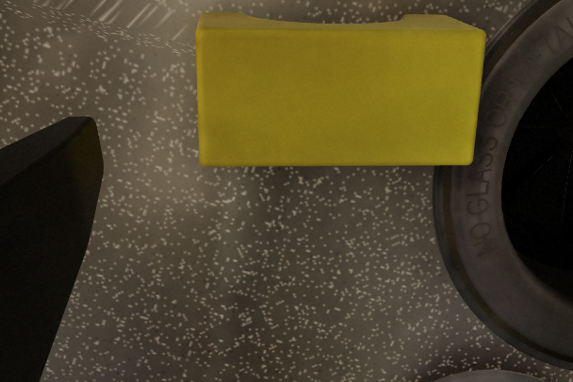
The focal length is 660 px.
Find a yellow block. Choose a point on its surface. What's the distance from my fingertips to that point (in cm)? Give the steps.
Where the fingertips would meet: pixel (346, 143), depth ≈ 11.1 cm
Yellow block: pixel (252, 74), depth ≈ 13.6 cm
Ahead = object depth - fingertip depth = 13.6 - 11.1 = 2.5 cm
Right of the fingertips ≈ -1.7 cm
Down from the fingertips ≈ -1.5 cm
Distance = √(ahead² + right² + down²) = √(2.5² + (-1.7)² + (-1.5)²) = 3.4 cm
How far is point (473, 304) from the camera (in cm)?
19.0
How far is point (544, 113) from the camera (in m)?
0.223
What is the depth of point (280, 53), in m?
0.135
